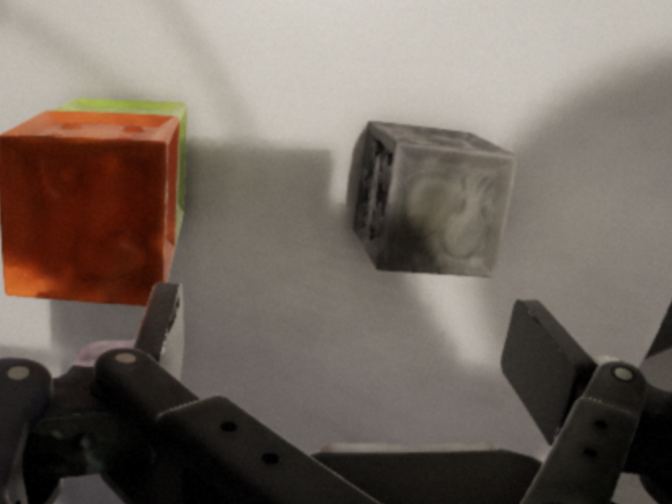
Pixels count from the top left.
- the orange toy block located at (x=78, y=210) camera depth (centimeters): 19
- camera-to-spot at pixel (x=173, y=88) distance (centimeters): 28
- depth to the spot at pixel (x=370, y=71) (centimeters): 29
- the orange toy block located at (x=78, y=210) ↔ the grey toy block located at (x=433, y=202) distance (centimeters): 14
